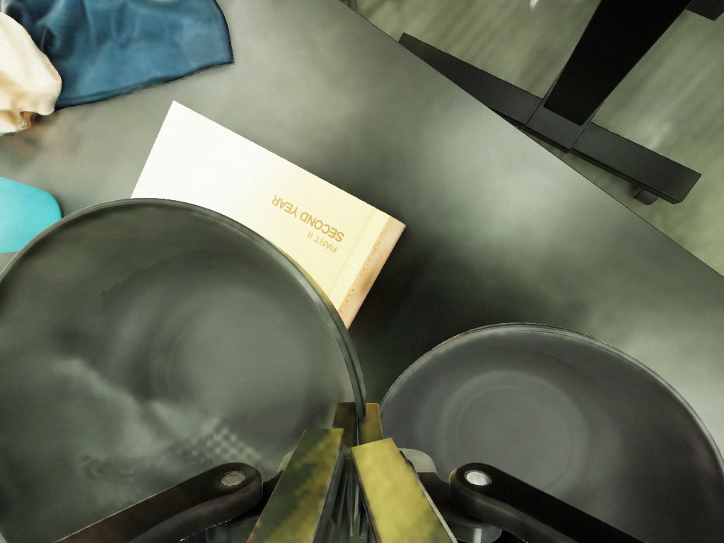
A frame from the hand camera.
Q: Quick one: how much further out is the surface at [495, 224] than the surface at [657, 428] in meters? Roughly is fine.
A: 0.06
Q: Work out how far the surface at [131, 255] is from the camera's viewpoint. Give it in meters. Roughly is fine.
A: 0.17
Q: I'm trying to tell which is farther from the camera, the surface at [105, 184] or the surface at [621, 77].
A: surface at [621, 77]
Q: From this vantage point, how far off is the surface at [507, 171] in meters? Roughly is fine.
A: 0.26
Q: Tell me the distance from the viewpoint to the surface at [549, 489]. Give it in meters. Roughly is fine.
A: 0.23
Q: How much distance lies between the surface at [549, 489] and the surface at [621, 77], point to point in meters? Roughly is fine.
A: 0.66
